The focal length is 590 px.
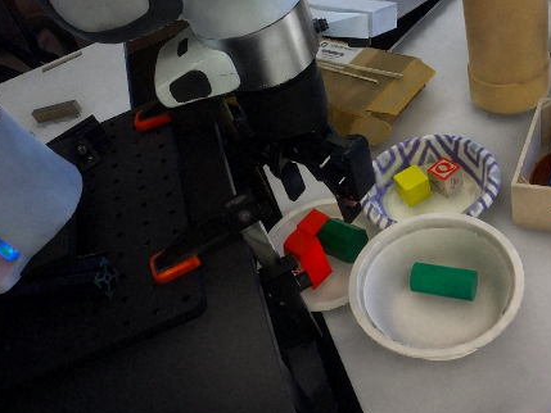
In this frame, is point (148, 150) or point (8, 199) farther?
point (148, 150)

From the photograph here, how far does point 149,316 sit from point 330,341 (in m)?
1.034

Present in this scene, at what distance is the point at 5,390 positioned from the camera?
471mm

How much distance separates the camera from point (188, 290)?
0.474m

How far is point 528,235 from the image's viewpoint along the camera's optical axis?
0.582 metres

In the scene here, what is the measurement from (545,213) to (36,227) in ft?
1.523

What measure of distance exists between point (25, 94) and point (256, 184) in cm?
32.9

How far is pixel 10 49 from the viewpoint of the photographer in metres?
2.027

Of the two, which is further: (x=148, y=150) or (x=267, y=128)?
(x=148, y=150)

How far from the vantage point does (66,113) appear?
71.8cm

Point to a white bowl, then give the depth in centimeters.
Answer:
(447, 337), 53.3 centimeters

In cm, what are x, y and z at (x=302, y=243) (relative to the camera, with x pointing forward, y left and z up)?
(59.4, -2.7, -3.7)

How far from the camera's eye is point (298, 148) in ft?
1.669

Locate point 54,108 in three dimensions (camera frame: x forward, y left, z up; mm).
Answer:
(715, 256, 114)

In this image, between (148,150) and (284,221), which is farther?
(284,221)

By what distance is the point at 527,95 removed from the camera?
672 millimetres

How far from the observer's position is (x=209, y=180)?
1.884 ft

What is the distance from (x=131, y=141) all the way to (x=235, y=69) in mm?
239

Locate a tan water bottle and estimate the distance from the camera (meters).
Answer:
(495,76), 0.664 meters
